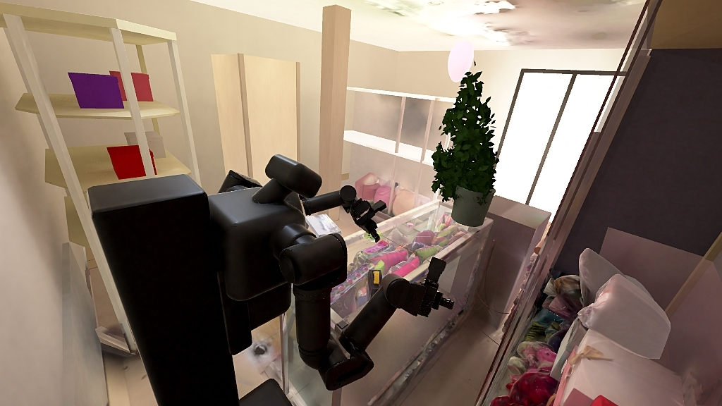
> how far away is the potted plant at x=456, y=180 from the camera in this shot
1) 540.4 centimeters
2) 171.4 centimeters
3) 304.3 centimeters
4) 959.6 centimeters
2) 171.4 centimeters
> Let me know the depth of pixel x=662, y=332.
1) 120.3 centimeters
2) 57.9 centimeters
2) 57.9 centimeters
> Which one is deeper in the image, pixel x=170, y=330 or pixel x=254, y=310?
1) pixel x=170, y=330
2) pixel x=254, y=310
2) pixel x=254, y=310
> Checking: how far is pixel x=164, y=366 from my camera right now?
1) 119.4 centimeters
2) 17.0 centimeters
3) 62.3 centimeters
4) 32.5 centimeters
3) 62.3 centimeters
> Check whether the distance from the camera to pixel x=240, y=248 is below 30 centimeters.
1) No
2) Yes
1) No
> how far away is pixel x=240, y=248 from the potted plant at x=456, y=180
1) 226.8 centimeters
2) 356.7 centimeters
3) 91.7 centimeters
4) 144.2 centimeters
4) 144.2 centimeters
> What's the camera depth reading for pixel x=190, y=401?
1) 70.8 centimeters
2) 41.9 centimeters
1) 70.8 centimeters
